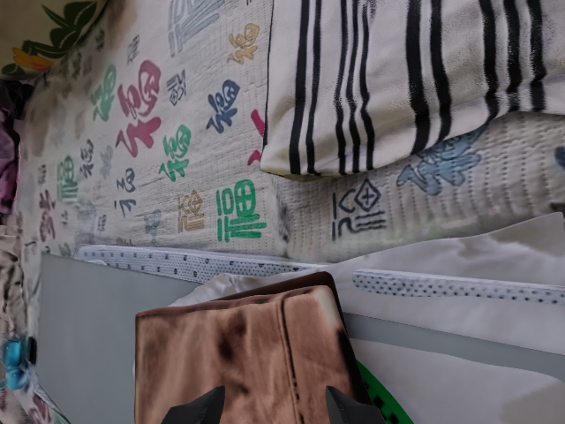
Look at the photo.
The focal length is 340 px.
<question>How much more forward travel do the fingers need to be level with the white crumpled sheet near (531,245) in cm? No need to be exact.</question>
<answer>about 10 cm</answer>
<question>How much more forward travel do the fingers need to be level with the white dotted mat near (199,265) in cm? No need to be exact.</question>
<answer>about 36 cm</answer>
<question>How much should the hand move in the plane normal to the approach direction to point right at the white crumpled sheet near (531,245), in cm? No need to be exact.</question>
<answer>right by 19 cm / up by 6 cm</answer>
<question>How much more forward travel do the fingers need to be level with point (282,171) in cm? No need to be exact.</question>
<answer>about 22 cm</answer>
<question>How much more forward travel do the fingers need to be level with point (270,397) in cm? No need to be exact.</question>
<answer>about 17 cm</answer>
